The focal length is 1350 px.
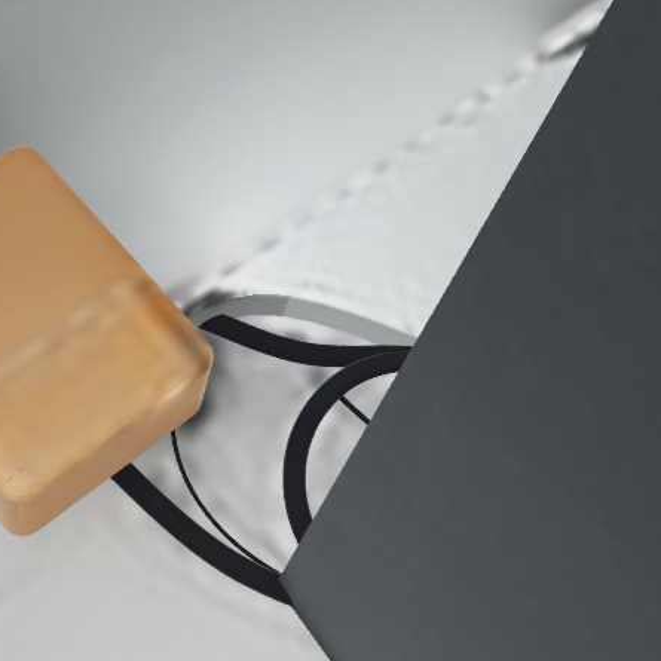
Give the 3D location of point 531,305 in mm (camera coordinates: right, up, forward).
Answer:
(38, 5, 255)

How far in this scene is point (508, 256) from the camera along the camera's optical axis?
0.827 ft

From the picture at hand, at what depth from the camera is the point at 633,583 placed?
278 millimetres

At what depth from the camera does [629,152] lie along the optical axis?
20.8 cm

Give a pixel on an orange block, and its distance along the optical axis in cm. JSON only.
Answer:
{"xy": [86, 351], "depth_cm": 44.9}

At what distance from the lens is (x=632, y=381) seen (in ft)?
0.788

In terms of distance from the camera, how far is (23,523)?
0.453 m

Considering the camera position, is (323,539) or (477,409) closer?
(477,409)

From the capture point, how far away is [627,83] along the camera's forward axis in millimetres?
200

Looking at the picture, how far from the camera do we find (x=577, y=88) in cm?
21.0

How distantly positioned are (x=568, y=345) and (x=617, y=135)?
0.177 feet

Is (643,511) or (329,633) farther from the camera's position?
(329,633)

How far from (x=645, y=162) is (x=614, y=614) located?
123mm

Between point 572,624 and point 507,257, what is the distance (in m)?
0.103

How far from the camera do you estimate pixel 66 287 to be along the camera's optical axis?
0.457 meters

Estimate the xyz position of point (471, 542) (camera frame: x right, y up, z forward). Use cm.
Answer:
(3.5, -5.3, 33.5)

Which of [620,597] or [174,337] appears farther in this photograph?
[174,337]

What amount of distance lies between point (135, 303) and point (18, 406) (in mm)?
54
